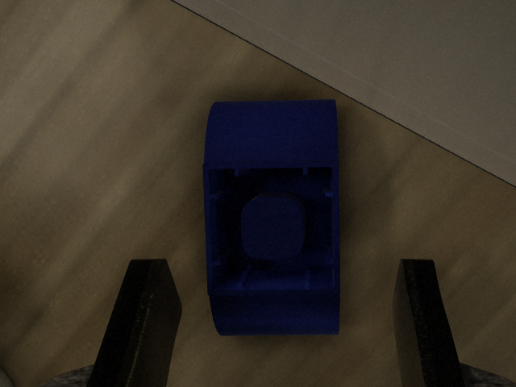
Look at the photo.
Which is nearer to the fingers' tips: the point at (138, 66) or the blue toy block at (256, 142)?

the blue toy block at (256, 142)

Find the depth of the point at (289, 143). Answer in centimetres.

approximately 10.6cm

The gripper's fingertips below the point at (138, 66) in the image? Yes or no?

yes

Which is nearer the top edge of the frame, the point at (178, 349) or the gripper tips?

the gripper tips

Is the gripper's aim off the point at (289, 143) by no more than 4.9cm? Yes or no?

yes

